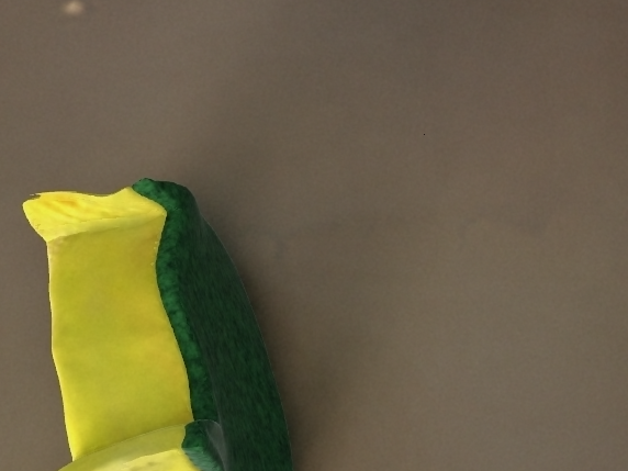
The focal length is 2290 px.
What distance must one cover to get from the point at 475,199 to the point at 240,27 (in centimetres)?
6.9

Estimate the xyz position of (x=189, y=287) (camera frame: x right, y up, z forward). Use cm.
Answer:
(-2.2, -0.9, 40.6)

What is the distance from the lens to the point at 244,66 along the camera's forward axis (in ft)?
1.522

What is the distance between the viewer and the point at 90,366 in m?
0.394

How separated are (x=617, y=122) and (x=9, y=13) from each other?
0.141 metres

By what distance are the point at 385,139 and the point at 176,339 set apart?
0.069m

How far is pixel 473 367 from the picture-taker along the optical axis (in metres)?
0.415

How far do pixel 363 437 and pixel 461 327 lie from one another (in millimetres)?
27

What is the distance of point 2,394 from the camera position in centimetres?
44.8

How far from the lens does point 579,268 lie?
41.7 cm

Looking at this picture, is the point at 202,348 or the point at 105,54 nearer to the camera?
the point at 202,348

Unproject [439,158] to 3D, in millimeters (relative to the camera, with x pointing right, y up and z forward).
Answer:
(24, 15, 438)

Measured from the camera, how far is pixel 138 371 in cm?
39.6

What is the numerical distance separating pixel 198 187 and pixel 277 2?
0.043 m

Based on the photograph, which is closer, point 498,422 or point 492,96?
point 498,422

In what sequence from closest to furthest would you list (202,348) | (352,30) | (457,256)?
(202,348) < (457,256) < (352,30)

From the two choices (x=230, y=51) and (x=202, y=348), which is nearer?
(x=202, y=348)

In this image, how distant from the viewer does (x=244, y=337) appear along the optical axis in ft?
1.382

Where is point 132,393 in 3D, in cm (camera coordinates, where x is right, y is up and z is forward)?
(-3.1, -2.7, 39.4)

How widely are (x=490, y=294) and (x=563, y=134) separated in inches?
1.37

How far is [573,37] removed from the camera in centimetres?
44.0

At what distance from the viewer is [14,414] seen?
44.5 cm

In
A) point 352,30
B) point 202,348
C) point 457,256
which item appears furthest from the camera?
point 352,30
